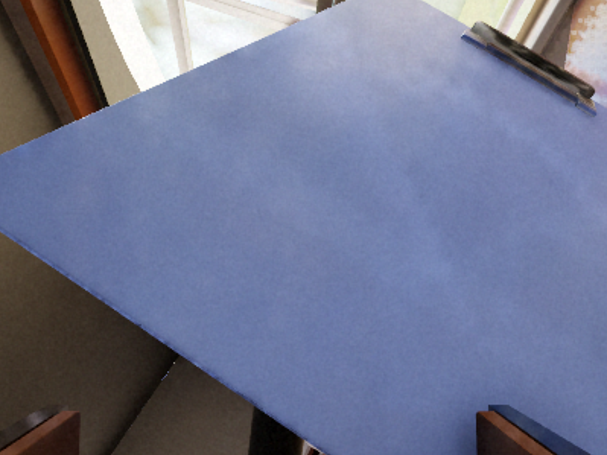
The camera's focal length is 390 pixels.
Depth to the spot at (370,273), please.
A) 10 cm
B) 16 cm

A

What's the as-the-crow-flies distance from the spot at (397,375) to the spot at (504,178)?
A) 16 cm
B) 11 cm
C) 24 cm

B

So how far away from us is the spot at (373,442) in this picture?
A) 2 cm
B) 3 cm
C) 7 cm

C

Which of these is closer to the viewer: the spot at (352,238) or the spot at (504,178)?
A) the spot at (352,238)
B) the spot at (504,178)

A

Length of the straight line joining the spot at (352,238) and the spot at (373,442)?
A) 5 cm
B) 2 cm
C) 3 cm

A

